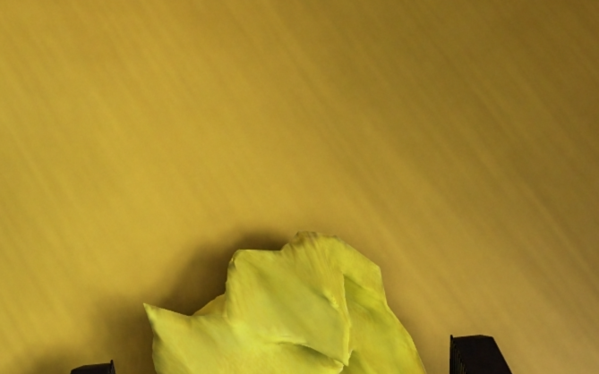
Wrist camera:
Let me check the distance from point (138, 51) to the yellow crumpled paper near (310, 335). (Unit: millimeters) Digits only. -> 94
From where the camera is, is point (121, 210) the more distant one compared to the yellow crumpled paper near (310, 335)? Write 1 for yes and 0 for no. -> 1
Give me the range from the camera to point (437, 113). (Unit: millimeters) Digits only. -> 215
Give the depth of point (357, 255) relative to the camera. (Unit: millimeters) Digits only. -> 181
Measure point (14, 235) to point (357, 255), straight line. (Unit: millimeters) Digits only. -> 88
